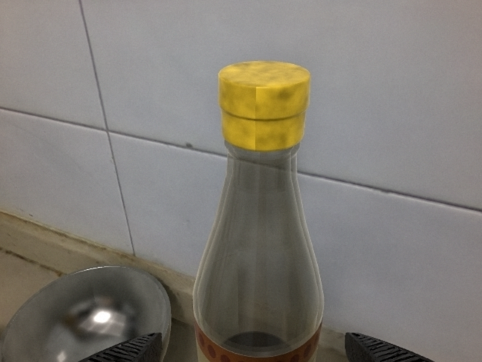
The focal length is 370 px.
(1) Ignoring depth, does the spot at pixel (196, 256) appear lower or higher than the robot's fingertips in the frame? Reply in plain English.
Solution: The spot at pixel (196, 256) is higher in the frame.
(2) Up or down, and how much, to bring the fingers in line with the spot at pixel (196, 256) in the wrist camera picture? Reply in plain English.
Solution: It's 0.008 meters up.
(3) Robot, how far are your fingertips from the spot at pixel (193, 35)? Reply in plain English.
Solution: The spot at pixel (193, 35) is 0.161 meters away.
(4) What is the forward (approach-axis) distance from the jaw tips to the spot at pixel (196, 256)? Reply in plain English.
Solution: Roughly 0.088 meters ahead of the tips.
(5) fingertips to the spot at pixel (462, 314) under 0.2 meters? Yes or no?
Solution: yes
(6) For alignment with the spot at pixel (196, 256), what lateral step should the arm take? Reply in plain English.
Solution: About 0.041 meters left.
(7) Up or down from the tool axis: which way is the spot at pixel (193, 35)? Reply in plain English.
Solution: Move up.
